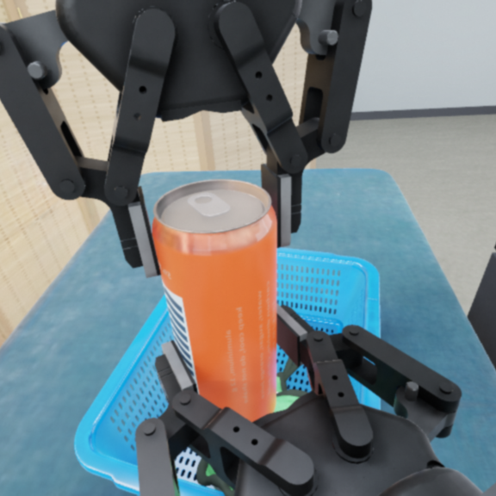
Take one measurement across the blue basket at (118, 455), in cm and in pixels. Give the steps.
True size ≈ 20.7 cm
Edges: (103, 477), (160, 299)
Apparent size = √((160 − 103)² + (477 − 299)²) = 187 px
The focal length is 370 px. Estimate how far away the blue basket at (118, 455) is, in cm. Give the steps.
Depth = focal length × true size ÷ apparent size = 370 × 20.7 ÷ 187 = 41.0 cm
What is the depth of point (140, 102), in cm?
12.8
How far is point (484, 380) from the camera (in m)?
0.477
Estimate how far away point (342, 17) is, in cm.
13.8
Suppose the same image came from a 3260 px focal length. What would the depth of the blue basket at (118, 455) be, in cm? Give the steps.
Depth = focal length × true size ÷ apparent size = 3260 × 20.7 ÷ 187 = 360.9 cm
